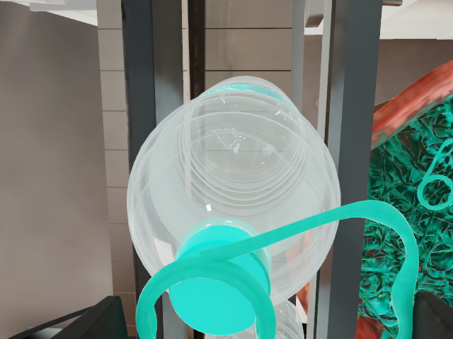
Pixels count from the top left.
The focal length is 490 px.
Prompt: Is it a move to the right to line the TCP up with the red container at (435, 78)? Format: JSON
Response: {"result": true}

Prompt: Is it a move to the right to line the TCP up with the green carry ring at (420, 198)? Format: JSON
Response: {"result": true}

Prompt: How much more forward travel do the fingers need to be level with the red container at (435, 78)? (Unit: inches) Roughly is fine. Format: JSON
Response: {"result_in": 13}

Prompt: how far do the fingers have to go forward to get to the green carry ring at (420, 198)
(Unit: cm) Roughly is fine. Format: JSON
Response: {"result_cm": 31}

